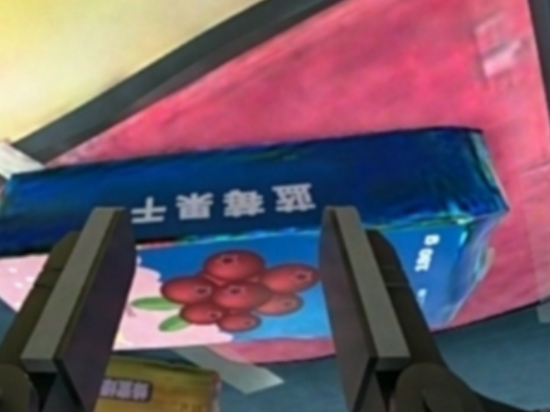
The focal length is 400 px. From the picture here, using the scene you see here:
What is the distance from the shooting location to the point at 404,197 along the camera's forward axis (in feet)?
0.558

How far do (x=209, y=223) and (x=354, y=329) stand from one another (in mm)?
103

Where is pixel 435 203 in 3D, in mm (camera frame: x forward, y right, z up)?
(169, 65, 4)

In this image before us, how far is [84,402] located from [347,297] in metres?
0.052

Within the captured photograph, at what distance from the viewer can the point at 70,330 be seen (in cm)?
6.9

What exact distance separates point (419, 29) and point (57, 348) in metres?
0.154

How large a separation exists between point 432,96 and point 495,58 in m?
0.027

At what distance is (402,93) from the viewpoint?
172 mm

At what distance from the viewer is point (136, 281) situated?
188mm

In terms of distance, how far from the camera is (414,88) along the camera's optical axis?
17.1 centimetres

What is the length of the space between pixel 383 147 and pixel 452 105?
3.6cm

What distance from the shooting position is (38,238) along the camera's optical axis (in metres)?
0.173

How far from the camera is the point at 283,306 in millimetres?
213

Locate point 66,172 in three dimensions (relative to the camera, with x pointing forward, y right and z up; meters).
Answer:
(0.190, -0.105, 0.019)

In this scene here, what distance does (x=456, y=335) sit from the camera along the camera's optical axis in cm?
37.6

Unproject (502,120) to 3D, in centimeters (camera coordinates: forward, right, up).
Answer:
(18.7, 10.5, 4.3)

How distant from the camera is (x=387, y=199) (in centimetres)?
17.0

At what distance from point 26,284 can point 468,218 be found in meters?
0.195
